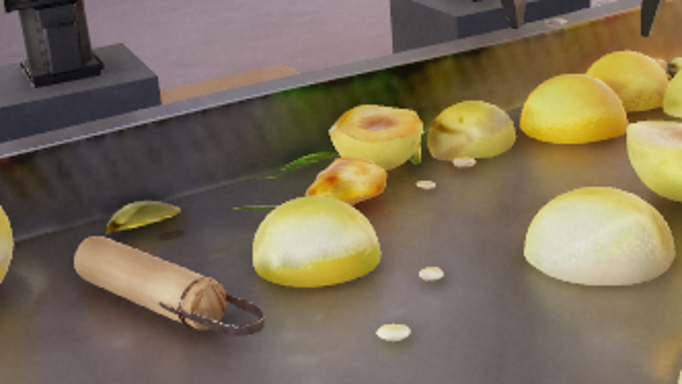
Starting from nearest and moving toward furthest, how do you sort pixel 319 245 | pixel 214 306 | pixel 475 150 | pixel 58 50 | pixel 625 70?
pixel 214 306, pixel 319 245, pixel 475 150, pixel 625 70, pixel 58 50

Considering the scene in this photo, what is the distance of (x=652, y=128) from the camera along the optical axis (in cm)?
58.4

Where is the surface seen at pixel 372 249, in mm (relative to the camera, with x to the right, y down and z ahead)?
(15, 28, 529)

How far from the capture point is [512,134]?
26.40 inches

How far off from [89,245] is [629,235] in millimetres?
253

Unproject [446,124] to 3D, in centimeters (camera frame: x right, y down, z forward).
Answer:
(6.3, -4.1, 66.0)

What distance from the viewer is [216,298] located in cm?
48.3

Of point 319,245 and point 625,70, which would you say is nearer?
point 319,245

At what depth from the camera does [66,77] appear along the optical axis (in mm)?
901

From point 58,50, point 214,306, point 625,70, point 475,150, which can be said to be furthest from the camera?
point 58,50

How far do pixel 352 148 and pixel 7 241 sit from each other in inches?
8.16

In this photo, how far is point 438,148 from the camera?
0.658 metres

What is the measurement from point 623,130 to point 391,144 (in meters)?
0.151

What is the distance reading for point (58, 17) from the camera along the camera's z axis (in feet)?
2.893

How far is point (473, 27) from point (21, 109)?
0.412 meters

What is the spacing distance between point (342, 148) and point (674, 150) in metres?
0.183

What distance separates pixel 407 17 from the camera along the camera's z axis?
1.081m

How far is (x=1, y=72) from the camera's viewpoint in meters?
0.951

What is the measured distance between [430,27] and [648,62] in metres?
0.352

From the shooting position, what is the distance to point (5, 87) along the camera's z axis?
0.904 metres

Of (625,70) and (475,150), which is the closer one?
(475,150)

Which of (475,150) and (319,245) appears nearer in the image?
(319,245)

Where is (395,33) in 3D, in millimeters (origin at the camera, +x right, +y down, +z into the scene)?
(55, -162, 1116)
